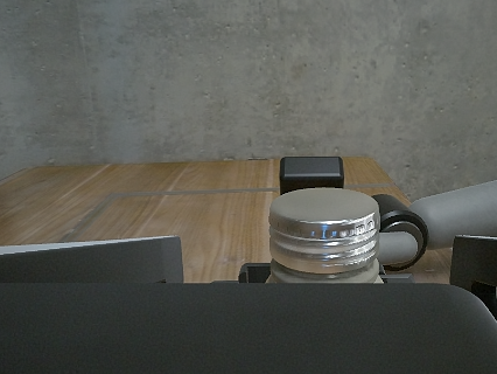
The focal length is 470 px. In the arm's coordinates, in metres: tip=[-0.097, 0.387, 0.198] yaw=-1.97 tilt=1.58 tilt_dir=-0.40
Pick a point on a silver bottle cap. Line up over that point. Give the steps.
Silver bottle cap: pixel (334, 229)
Going straight down, the gripper lands: below the image
Error right in the image ~ 0.006 m
Error up in the image ~ 0.022 m
Image right, in the arm's axes = (cos(yaw), sin(yaw)) = (cos(-1.97), sin(-1.97)) = (-0.389, -0.921)
Image up, in the arm's axes = (-sin(yaw), cos(yaw)) = (0.921, -0.389)
Move = error right * image right + error up * image up = 0.006 * (-0.389, -0.921) + 0.022 * (0.921, -0.389) = (0.018, -0.014) m
Goal = tip + move = (-0.097, 0.387) + (0.018, -0.014) = (-0.079, 0.373) m
Distance to move = sqrt(0.018**2 + (-0.014)**2) = 0.023 m
Lined up before moving (within 0.02 m)? 0.023 >= 0.02, so no
